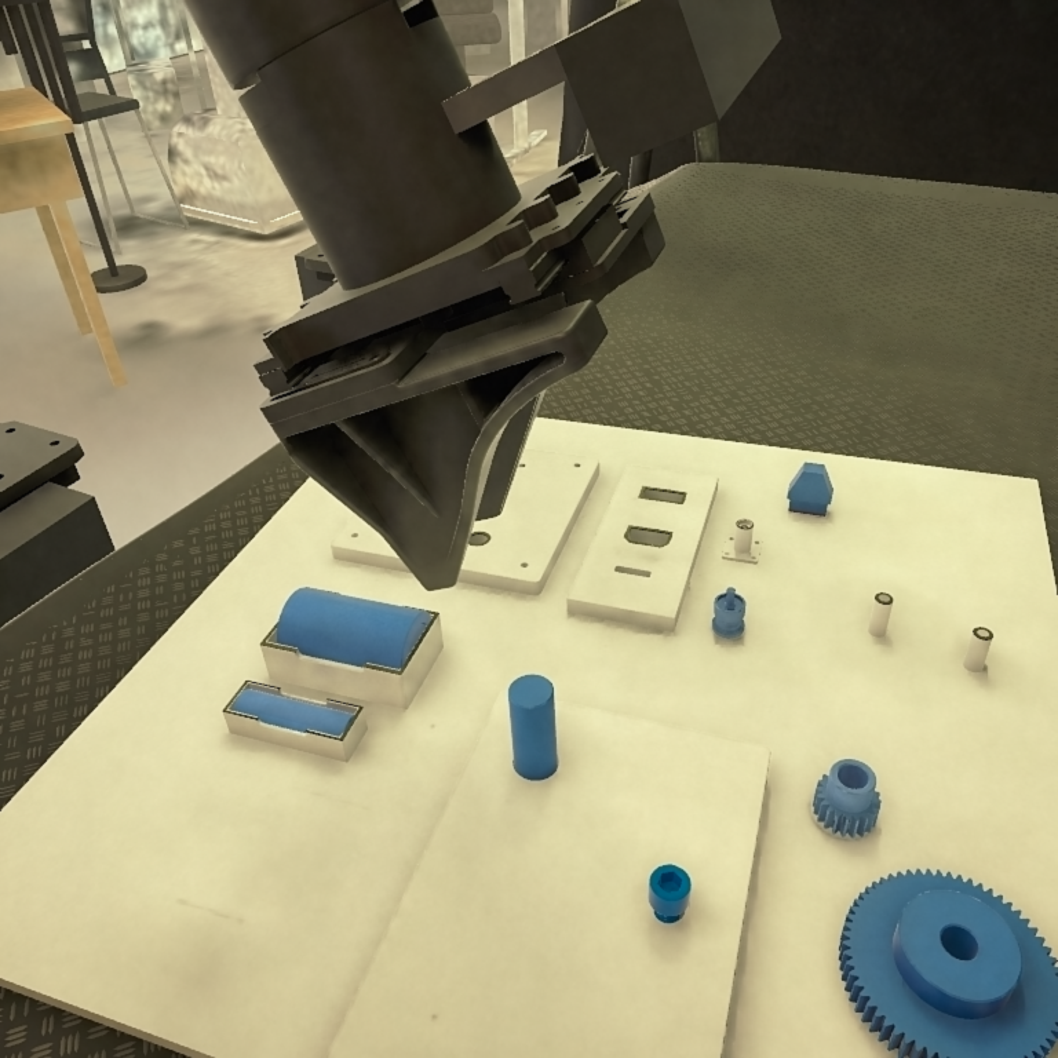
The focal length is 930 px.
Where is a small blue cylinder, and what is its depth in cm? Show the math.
Pixel: (663, 901)
Edge pixels: (666, 922), (672, 864)
Apparent size = sqrt((672 - 666)^2 + (922 - 864)^2) = 58 px
Real size ≈ 1.8 cm
Distance = focal length * real size / apparent size = 930 * 1.8 / 58 = 28.9 cm
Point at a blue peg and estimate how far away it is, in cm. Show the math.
Pixel: (537, 710)
Edge pixels: (511, 728), (556, 726)
Apparent size = sqrt((556 - 511)^2 + (728 - 726)^2) = 45 px
Real size ≈ 1.6 cm
Distance = focal length * real size / apparent size = 930 * 1.6 / 45 = 33.1 cm
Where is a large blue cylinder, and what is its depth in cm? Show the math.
Pixel: (349, 642)
Edge pixels: (279, 616), (415, 643)
Apparent size = sqrt((415 - 279)^2 + (643 - 616)^2) = 139 px
Real size ≈ 5.9 cm
Distance = focal length * real size / apparent size = 930 * 5.9 / 139 = 39.5 cm
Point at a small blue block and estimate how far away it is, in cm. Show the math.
Pixel: (810, 500)
Edge pixels: (807, 513), (814, 462)
Apparent size = sqrt((814 - 807)^2 + (513 - 462)^2) = 51 px
Real size ≈ 2.7 cm
Distance = focal length * real size / apparent size = 930 * 2.7 / 51 = 49.2 cm
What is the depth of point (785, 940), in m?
0.30
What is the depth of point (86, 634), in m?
0.44
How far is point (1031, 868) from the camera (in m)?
0.31
